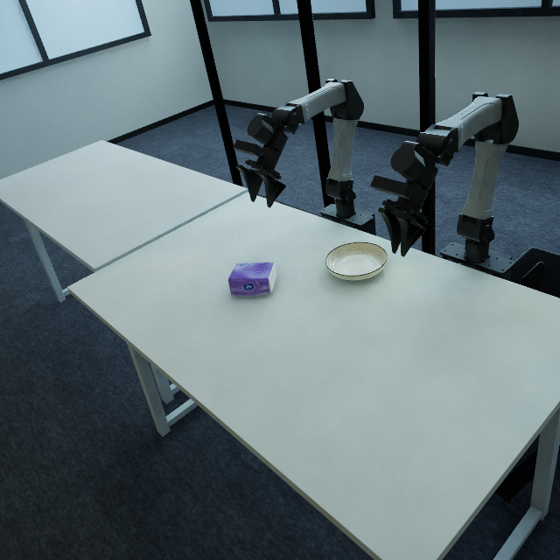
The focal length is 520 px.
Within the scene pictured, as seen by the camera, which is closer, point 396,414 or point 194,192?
point 396,414

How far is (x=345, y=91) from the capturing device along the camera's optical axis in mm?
1560

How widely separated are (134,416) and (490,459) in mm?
1681

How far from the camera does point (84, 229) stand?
2065 millimetres

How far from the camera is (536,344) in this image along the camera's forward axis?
117.0 cm

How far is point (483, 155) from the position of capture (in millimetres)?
1306

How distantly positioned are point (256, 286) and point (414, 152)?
60.9 centimetres

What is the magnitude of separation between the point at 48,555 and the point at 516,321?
5.594 ft

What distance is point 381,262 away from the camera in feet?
5.000

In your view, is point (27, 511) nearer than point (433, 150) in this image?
No

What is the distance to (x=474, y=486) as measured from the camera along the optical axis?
0.917 metres

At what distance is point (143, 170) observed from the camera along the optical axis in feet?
8.255

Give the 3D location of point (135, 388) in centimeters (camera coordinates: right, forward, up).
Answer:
(-67.5, 240.5, -50.4)

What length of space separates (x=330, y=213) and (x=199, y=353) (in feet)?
2.495

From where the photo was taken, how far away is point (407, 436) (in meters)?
1.027

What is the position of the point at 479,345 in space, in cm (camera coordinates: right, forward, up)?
(46.2, 119.8, -15.1)

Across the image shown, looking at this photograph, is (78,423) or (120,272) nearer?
(120,272)
